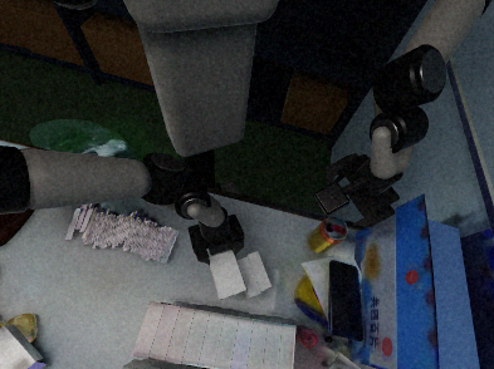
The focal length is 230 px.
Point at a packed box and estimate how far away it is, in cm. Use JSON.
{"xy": [152, 311], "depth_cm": 43.6}
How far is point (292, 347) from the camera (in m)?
0.448
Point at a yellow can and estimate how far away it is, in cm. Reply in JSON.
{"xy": [331, 227], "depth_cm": 56.5}
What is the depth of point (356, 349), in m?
0.521
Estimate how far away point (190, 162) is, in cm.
74.3
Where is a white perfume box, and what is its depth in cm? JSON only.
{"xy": [5, 357], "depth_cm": 41.6}
